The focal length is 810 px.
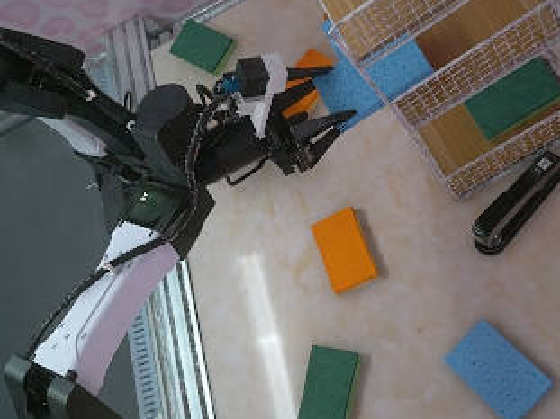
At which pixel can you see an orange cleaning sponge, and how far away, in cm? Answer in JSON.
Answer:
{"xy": [348, 252], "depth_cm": 115.5}

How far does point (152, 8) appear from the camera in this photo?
150.9cm

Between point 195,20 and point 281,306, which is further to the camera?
point 195,20

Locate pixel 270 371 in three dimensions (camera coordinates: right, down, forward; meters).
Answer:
(-0.013, 0.236, 1.172)

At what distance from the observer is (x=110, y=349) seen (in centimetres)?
82.3

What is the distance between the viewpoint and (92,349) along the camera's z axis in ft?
2.615

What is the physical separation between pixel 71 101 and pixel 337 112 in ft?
1.148

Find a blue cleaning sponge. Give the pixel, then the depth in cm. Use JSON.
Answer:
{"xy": [503, 364], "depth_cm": 101.7}

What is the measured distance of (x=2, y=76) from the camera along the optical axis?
39.22 inches

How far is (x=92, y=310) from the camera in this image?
0.809m

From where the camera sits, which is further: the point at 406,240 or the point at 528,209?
the point at 406,240

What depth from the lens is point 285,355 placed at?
117.0 cm

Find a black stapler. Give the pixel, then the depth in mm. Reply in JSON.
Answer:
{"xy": [488, 225], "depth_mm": 1031}

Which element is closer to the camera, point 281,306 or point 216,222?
point 281,306

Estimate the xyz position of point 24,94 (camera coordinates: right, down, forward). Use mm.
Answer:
(-315, -142, 990)

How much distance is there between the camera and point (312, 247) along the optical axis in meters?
1.205

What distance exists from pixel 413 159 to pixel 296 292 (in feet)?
0.843

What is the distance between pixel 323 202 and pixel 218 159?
0.358 m

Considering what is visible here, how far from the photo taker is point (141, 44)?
150.4cm

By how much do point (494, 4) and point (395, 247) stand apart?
1.221ft
